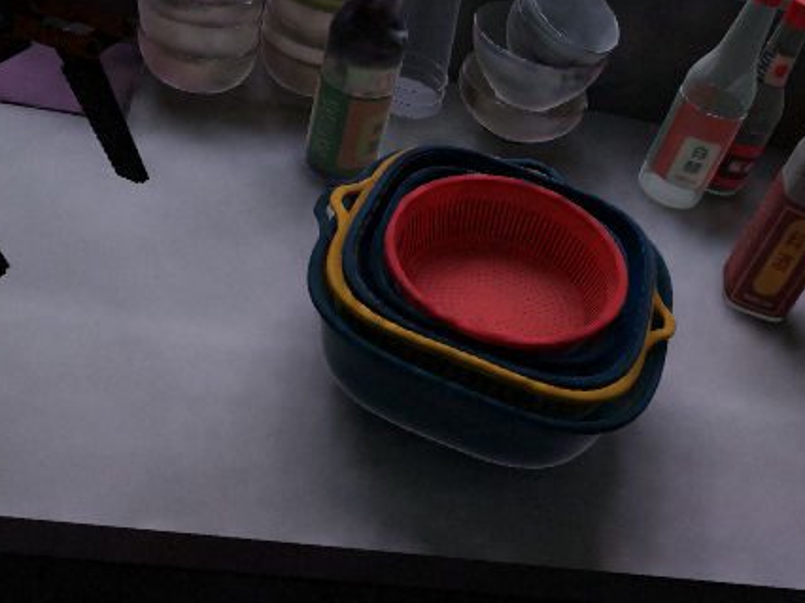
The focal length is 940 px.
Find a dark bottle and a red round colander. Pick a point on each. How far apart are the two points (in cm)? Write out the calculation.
Dark bottle: at (365, 84), depth ≈ 78.7 cm
Red round colander: at (460, 227), depth ≈ 73.1 cm
Gap in the image plane ≈ 14.5 cm
Depth gap = 78.7 − 73.1 = 5.6 cm
Total distance = √(gap in the image plane² + depth gap²) = √(14.5² + 5.6²) = 15.5 cm
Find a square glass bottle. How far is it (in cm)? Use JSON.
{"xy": [794, 227], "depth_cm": 80.1}
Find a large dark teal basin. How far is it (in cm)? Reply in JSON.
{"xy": [499, 431], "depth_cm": 59.6}
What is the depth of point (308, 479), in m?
0.613
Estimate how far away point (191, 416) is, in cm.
62.6
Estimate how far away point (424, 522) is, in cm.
61.0
